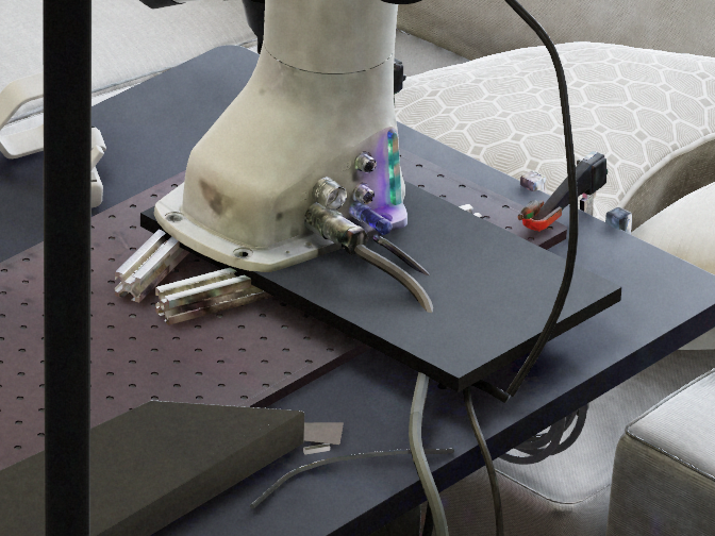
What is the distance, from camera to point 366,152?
11.933 feet

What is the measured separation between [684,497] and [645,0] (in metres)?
0.817

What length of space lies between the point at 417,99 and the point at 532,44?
0.426 m

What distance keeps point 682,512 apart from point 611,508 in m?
0.089

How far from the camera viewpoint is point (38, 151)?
12.564ft

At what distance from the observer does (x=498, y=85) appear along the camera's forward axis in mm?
4297

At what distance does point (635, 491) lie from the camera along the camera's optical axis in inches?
156.47

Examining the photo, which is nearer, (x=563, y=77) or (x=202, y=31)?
(x=563, y=77)

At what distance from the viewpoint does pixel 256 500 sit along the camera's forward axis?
132.99 inches

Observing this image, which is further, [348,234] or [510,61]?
[510,61]

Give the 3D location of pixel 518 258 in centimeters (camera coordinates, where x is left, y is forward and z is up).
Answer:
(-13.4, 363.3, 0.8)

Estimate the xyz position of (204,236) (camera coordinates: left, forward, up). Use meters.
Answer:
(0.127, 3.627, 0.026)

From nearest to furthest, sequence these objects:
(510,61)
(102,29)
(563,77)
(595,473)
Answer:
(563,77)
(595,473)
(510,61)
(102,29)

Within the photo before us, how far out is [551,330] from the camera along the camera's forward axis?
3.506m

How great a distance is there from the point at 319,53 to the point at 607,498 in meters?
0.636

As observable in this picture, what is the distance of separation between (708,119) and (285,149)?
2.662 feet

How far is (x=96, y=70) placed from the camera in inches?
184.65

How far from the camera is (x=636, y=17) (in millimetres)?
4597

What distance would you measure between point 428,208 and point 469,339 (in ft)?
0.690

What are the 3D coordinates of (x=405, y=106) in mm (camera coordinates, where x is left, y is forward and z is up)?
(-48, 4296, 159)

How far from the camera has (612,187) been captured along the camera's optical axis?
4.143 m

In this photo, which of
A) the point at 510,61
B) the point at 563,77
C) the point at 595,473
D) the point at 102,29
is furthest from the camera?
the point at 102,29

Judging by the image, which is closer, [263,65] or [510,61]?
[263,65]
